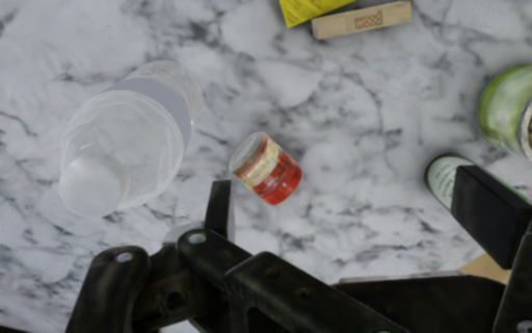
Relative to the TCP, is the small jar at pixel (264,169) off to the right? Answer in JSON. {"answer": false}
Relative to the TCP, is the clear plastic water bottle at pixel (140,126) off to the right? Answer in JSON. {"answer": false}
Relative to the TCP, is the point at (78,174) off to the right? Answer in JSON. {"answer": false}
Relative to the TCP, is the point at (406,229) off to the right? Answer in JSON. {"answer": true}
